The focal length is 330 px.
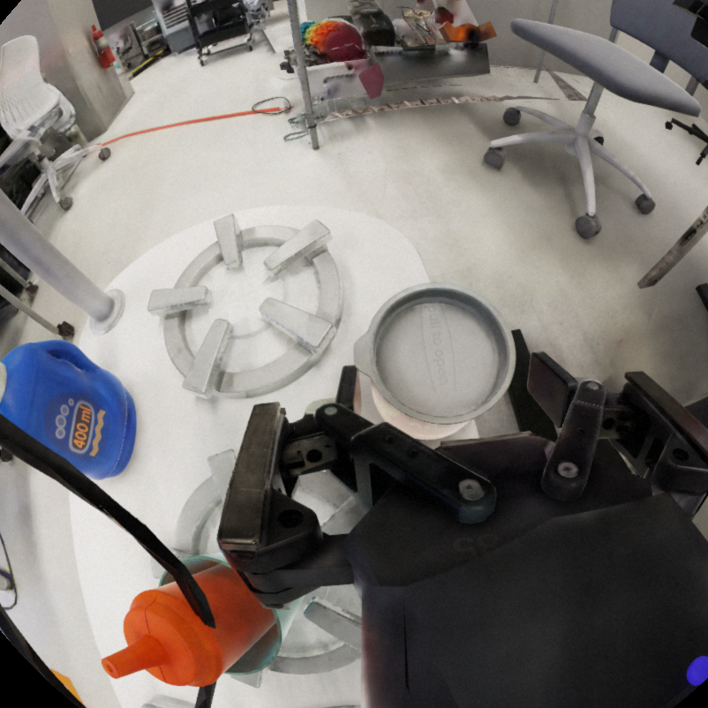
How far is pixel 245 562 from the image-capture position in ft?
0.198

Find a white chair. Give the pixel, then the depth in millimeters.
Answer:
(52, 177), 1015 millimeters

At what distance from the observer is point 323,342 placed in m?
0.180

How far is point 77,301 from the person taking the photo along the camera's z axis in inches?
7.67

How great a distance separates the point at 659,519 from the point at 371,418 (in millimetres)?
160

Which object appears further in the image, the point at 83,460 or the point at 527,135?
the point at 527,135

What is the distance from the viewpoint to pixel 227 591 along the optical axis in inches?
3.42

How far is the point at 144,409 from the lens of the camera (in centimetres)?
20.0

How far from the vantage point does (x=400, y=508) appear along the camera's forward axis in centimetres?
7.3

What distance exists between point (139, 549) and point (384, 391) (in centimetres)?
19.6

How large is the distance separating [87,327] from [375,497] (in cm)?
28.8

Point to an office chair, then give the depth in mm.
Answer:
(623, 64), 371 mm

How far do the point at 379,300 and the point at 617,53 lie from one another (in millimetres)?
1052

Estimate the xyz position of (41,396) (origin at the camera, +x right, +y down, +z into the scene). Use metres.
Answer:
(-0.159, 0.026, 0.116)

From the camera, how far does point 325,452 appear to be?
0.112m

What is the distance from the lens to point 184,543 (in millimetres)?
155

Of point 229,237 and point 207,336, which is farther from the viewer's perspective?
point 229,237

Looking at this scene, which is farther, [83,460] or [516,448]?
[83,460]

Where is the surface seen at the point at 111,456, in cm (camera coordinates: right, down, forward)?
(-15.2, 6.7, 16.4)
